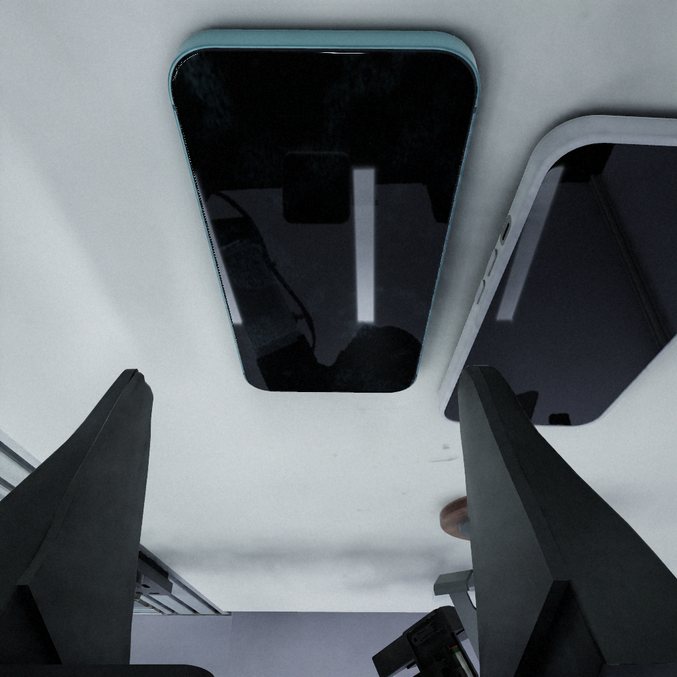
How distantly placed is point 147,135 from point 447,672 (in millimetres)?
466

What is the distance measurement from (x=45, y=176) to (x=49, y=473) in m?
0.085

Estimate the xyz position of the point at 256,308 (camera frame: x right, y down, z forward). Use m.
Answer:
(-0.028, -0.010, 0.190)

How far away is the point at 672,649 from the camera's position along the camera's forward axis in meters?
0.090

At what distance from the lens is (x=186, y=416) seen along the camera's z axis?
0.900 ft

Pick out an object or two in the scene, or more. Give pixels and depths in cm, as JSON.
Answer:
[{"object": "phone", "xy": [332, 215], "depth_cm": 15.5}]

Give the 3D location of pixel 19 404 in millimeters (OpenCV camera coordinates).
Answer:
(-154, 32, 266)

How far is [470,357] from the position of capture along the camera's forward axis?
20.9cm

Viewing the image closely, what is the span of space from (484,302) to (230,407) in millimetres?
139

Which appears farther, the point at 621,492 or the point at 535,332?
the point at 621,492

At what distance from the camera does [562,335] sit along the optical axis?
196 mm

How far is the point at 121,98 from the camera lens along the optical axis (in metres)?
0.136

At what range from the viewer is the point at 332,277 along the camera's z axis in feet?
0.578

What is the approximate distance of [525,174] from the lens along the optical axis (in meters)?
0.147

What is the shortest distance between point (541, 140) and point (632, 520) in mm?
352

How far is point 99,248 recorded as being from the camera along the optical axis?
17.9 cm

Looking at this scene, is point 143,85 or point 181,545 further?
point 181,545

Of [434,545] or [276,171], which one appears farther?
[434,545]
